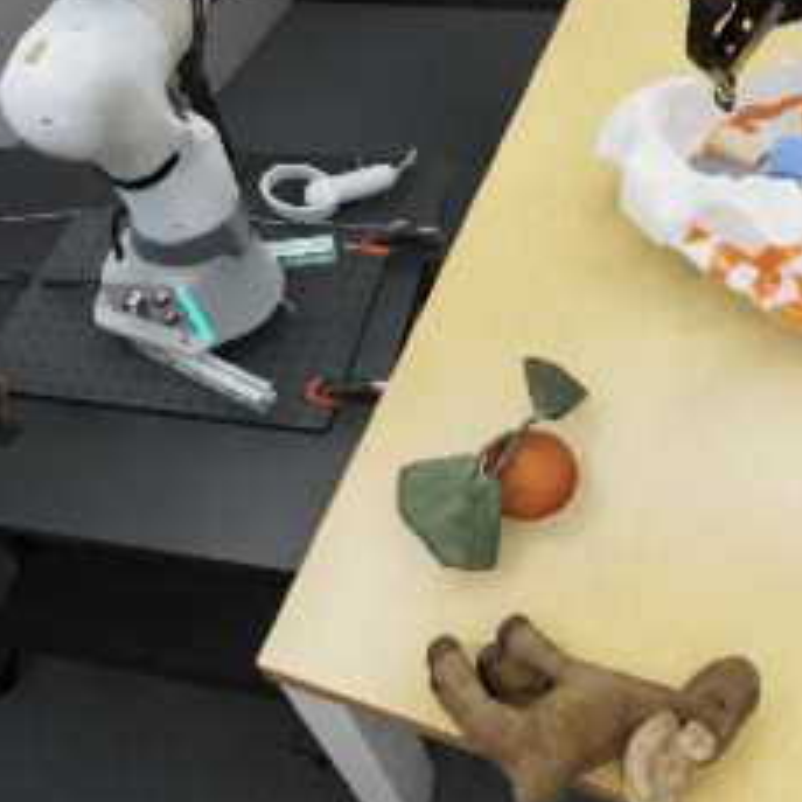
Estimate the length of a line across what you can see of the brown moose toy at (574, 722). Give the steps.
True size ~ 19.5 cm
Edge pixels: (434, 695), (724, 751)
Size in pixels = sqrt((724 - 434)**2 + (751 - 695)**2) = 295 px
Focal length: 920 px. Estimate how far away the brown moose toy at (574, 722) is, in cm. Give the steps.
Distance = focal length * true size / size in pixels = 920 * 19.5 / 295 = 60.8 cm
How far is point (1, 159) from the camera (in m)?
1.409
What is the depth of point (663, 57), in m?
1.165
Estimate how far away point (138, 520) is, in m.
0.939
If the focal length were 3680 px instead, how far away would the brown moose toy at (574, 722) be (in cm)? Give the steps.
Distance = focal length * true size / size in pixels = 3680 * 19.5 / 295 = 243.3 cm
